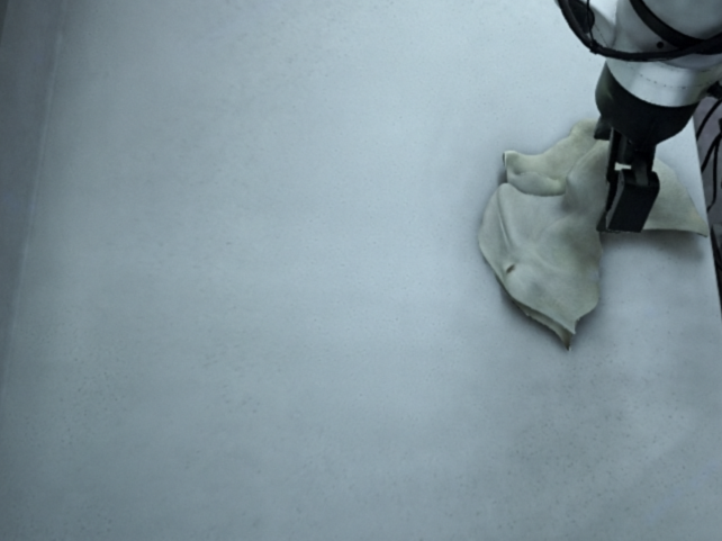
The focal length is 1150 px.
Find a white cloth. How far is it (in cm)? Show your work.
Pixel: (516, 242)
Edge pixels: (479, 227), (599, 235)
Apparent size = √((599 - 479)² + (235 - 227)²) = 120 px
Actual size ≈ 10.9 cm
Depth = focal length × actual size / apparent size = 1150 × 10.9 / 120 = 104.5 cm
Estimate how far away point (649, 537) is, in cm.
89.8
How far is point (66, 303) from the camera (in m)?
1.024
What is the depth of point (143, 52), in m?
1.147
